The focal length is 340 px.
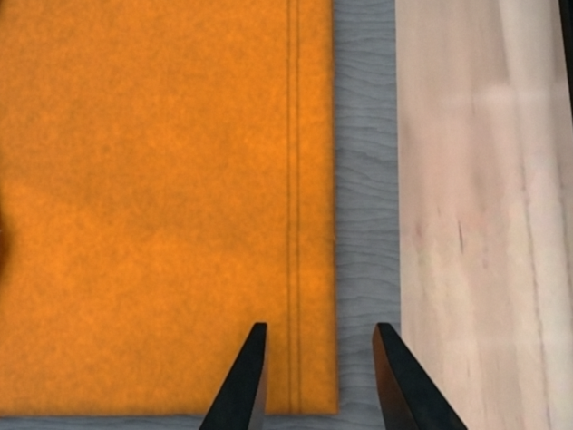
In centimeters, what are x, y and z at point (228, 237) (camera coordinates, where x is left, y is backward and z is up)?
(2.3, -13.5, -0.9)

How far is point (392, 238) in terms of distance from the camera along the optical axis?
137mm

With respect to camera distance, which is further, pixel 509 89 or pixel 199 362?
pixel 509 89

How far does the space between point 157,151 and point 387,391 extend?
0.120 meters

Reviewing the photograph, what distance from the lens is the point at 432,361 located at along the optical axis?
0.205 metres

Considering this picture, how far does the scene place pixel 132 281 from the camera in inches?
5.31

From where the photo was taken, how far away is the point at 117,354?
13.2 cm

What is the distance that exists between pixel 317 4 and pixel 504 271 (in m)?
0.186

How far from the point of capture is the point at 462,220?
0.212 m

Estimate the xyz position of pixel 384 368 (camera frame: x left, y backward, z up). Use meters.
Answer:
(-0.027, -0.092, -0.043)

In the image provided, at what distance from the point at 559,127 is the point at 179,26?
231 millimetres

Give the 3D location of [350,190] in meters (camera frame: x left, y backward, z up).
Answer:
(-0.026, -0.140, 0.010)

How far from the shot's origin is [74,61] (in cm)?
14.4

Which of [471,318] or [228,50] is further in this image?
[471,318]

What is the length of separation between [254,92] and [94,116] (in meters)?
0.066

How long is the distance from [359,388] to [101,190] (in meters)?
0.131

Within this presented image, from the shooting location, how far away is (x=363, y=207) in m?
0.139

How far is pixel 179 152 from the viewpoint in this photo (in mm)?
139

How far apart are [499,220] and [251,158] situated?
0.167m

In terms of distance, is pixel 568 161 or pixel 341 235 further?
pixel 568 161

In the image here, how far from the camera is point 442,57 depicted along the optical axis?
0.223 m
